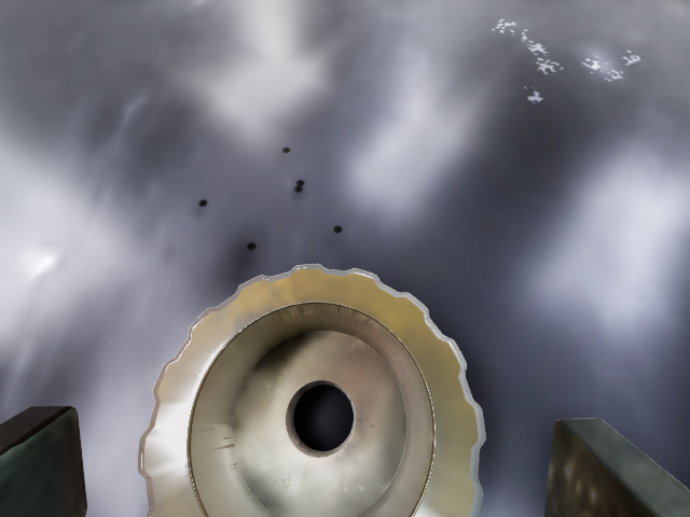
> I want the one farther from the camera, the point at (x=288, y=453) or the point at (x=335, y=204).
The point at (x=335, y=204)
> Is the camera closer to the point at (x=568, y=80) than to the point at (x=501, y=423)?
Nope
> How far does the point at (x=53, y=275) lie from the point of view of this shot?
98 millimetres
